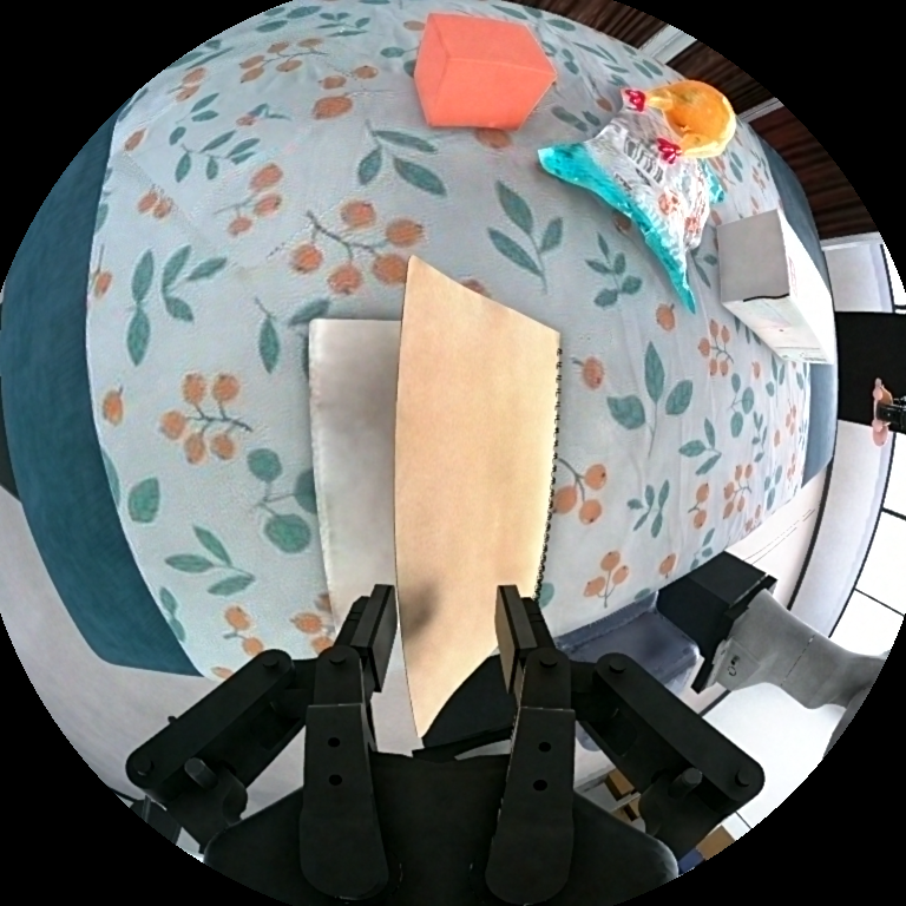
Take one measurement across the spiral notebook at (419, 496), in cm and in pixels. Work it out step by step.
Physical size ≈ 14.5 cm
Edges: (316, 496), (553, 496)
Size in pixels = 553 - 316 = 237 px
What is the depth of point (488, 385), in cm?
13.6
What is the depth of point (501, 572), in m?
0.174
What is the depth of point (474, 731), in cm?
28.1
